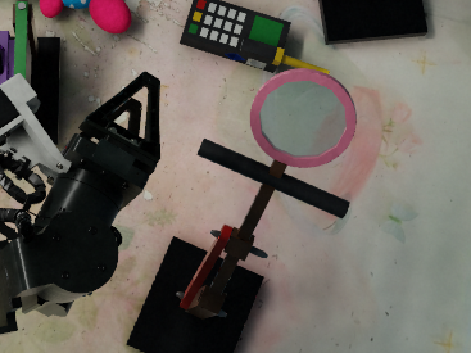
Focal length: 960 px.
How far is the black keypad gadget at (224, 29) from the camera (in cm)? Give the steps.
Physical size ≈ 11.6 cm
Edge pixels: (187, 18), (283, 48)
Size in pixels = sqrt((283 - 187)^2 + (48 - 18)^2) = 101 px
Distance from the camera = focal length * physical size / size in pixels = 960 * 11.6 / 101 = 110.3 cm
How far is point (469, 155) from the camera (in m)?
1.117
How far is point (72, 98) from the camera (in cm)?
112.7
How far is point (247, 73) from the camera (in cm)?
113.7
